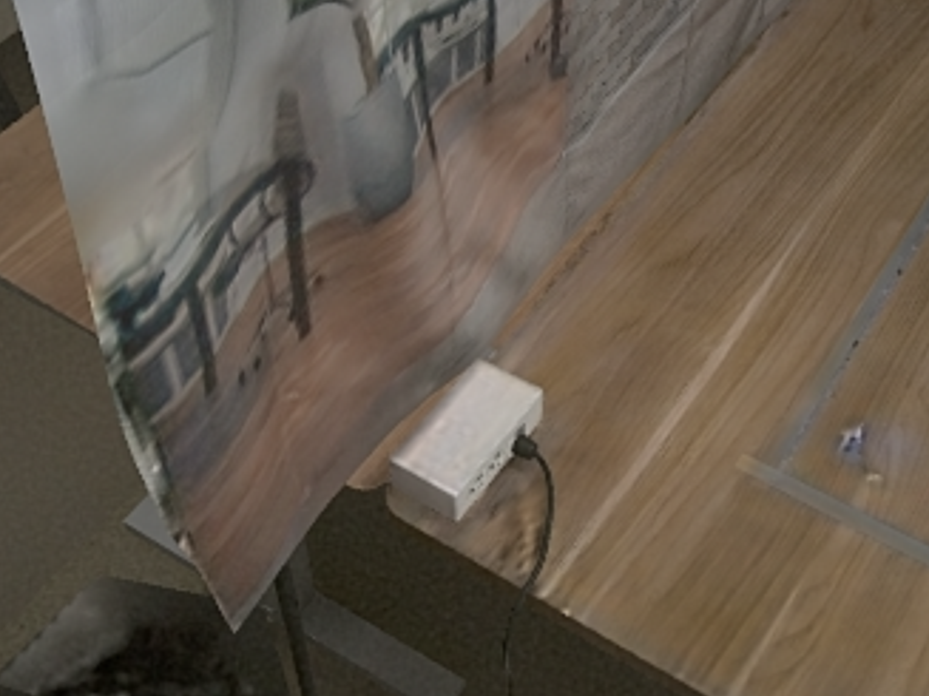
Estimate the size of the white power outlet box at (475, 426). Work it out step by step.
True span ≈ 14.5 cm
Opposite edges: (415, 499), (516, 377)
Span in the image = √((516 - 415)² + (499 - 377)²) = 158 px
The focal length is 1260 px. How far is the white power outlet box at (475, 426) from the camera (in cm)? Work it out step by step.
Distance = focal length × true span / span in the image = 1260 × 14.5 / 158 = 115.6 cm
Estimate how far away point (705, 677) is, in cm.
99.9
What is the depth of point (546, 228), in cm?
130.1
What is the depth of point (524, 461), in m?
1.13
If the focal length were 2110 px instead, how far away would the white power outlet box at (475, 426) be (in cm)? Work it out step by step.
Distance = focal length × true span / span in the image = 2110 × 14.5 / 158 = 193.6 cm
